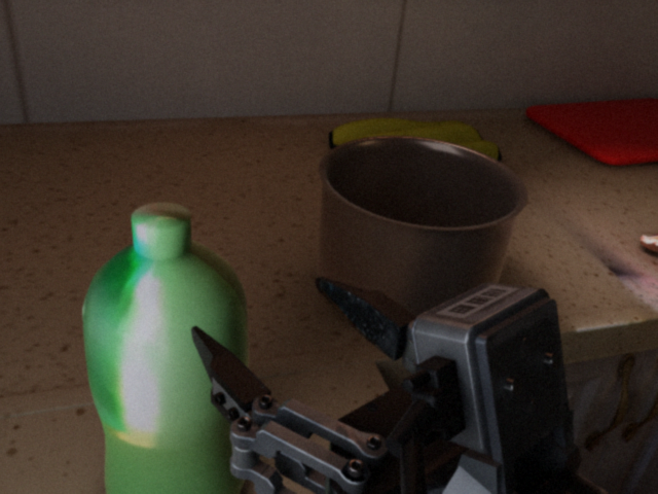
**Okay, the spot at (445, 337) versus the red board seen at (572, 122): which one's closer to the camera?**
The spot at (445, 337)

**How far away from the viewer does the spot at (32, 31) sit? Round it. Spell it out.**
Ninety-three centimetres

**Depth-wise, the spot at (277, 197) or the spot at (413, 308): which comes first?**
The spot at (413, 308)

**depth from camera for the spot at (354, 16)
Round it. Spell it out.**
One hundred six centimetres

